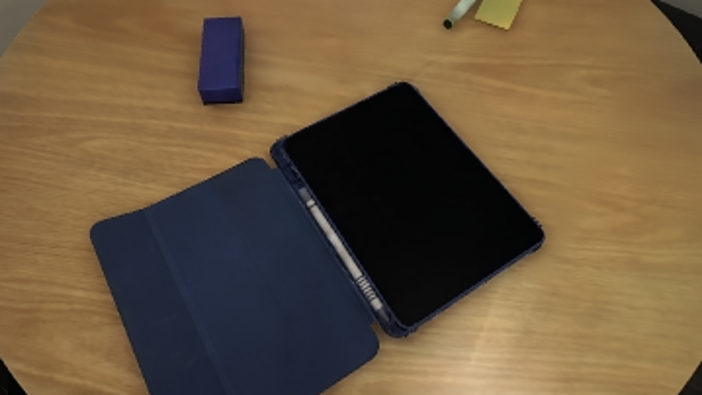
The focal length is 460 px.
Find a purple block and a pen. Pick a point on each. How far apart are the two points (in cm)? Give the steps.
Purple block: at (221, 71), depth ≈ 56.2 cm
Pen: at (331, 233), depth ≈ 47.7 cm
Difference in the image plane ≈ 23.0 cm
Depth difference = 56.2 − 47.7 = 8.5 cm
Distance = √(difference in the image plane² + depth difference²) = √(23.0² + 8.5²) = 24.5 cm
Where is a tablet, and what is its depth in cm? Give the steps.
Pixel: (425, 223)
Opposite edges: (133, 351), (498, 180)
Apparent size = √((498 − 133)² + (351 − 180)²) = 403 px
True size ≈ 39.8 cm
Depth = focal length × true size ÷ apparent size = 460 × 39.8 ÷ 403 = 45.4 cm
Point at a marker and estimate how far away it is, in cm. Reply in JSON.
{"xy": [458, 12], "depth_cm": 63.8}
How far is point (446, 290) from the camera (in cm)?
44.9
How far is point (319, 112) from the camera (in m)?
0.57
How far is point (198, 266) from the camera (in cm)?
46.4
